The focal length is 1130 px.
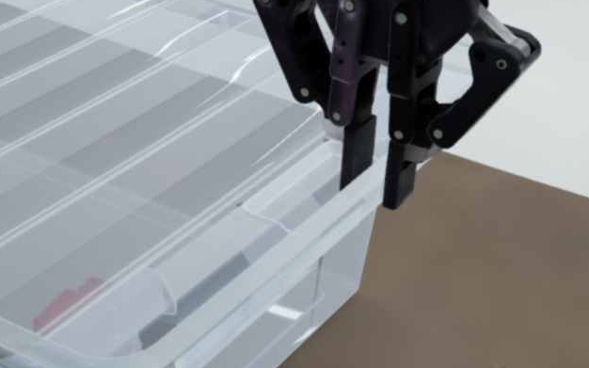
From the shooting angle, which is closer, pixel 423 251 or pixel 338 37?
pixel 338 37

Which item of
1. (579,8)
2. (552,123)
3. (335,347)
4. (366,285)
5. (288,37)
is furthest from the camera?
(579,8)

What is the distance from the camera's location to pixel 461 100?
0.487m

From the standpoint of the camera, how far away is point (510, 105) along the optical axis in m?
1.069

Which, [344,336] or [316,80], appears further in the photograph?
[344,336]

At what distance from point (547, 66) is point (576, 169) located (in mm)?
215

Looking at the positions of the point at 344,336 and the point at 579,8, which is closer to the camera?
the point at 344,336

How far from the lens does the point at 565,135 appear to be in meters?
1.022

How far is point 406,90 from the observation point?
495 millimetres

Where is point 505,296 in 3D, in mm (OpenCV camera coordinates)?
(150, 79, 800)

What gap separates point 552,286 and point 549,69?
0.392m

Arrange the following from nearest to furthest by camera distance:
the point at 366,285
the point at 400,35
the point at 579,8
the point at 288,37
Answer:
the point at 400,35 < the point at 288,37 < the point at 366,285 < the point at 579,8

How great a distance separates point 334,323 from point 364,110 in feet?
0.863

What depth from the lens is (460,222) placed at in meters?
0.881

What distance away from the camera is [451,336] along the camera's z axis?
2.481ft

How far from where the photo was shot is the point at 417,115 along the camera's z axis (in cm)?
51.1

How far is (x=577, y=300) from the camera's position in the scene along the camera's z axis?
2.620 feet

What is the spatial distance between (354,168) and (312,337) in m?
0.235

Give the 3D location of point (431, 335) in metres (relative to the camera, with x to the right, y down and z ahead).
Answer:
(0.092, 0.101, 0.756)

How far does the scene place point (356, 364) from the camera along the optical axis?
2.382 feet

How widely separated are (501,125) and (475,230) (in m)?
0.189

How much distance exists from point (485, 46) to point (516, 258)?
397 mm

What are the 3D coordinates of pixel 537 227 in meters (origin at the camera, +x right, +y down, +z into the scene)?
(0.190, 0.034, 0.880)
